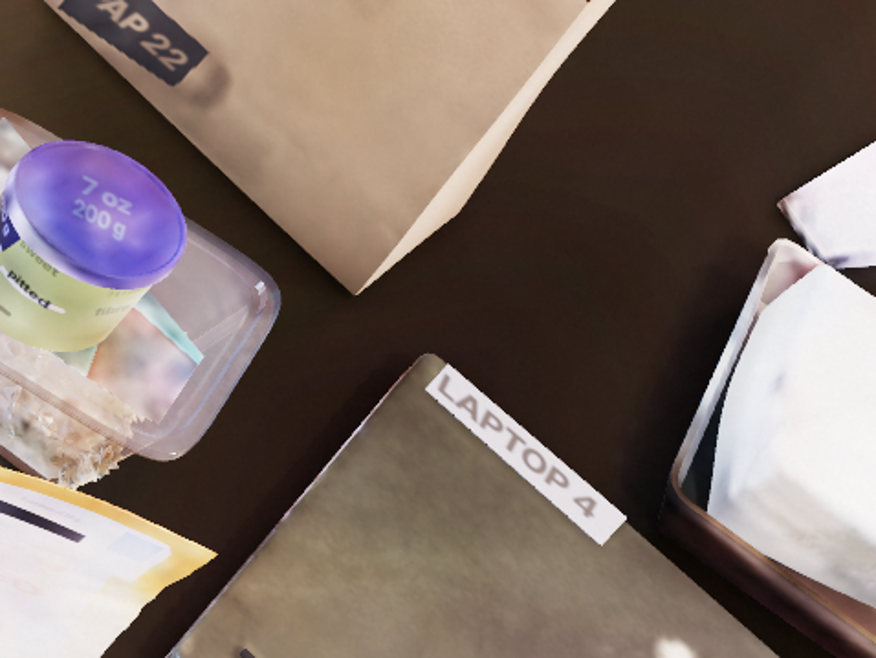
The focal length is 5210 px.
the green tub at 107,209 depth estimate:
8.0 ft.
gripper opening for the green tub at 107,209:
0.3 ft.
